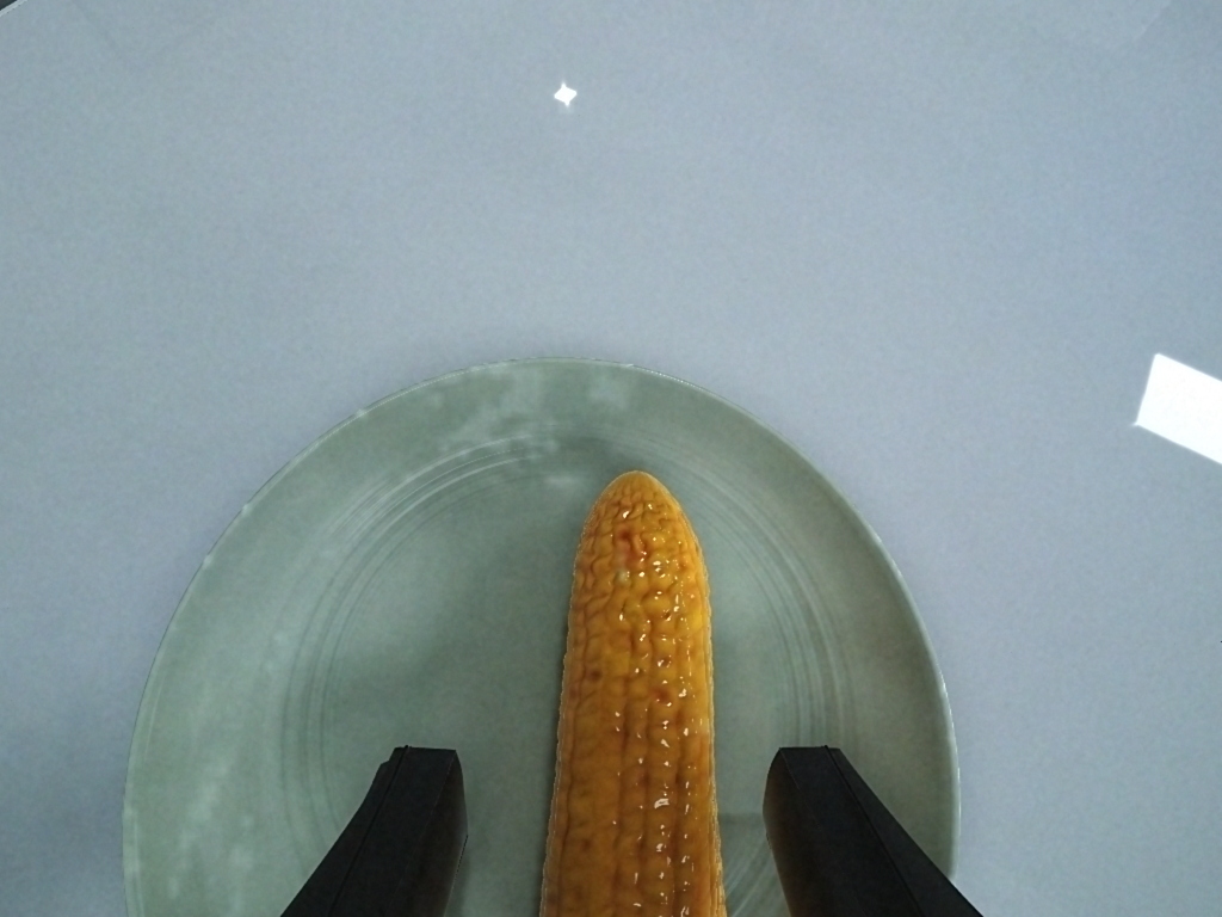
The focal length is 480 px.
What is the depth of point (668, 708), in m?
0.10
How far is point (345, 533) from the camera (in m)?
0.15
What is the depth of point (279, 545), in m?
0.14
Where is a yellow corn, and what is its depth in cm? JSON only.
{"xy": [658, 635], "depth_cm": 10.6}
